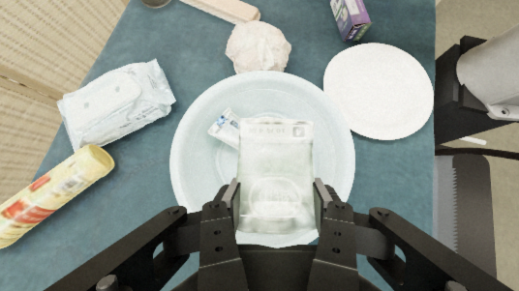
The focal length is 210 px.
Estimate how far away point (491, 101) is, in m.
0.396
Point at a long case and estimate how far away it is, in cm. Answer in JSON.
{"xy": [214, 3], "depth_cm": 47.5}
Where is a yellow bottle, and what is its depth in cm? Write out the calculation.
Location: (91, 161)
Edge pixels: (28, 185), (49, 215)
Span in pixels = sqrt((49 - 28)^2 + (215 - 185)^2) = 37 px
Physical span ≈ 5.6 cm
Depth = focal length * physical span / span in pixels = 210 * 5.6 / 37 = 31.8 cm
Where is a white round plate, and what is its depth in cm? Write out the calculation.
Location: (364, 74)
Edge pixels: (351, 47), (411, 133)
Span in pixels = sqrt((411 - 351)^2 + (133 - 47)^2) = 105 px
Physical span ≈ 20.5 cm
Depth = focal length * physical span / span in pixels = 210 * 20.5 / 105 = 41.0 cm
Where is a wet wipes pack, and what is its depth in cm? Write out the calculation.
Location: (125, 101)
Edge pixels: (101, 75), (129, 133)
Span in pixels = sqrt((129 - 101)^2 + (133 - 75)^2) = 64 px
Physical span ≈ 11.0 cm
Depth = focal length * physical span / span in pixels = 210 * 11.0 / 64 = 36.1 cm
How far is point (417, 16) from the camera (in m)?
0.485
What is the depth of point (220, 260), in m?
0.065
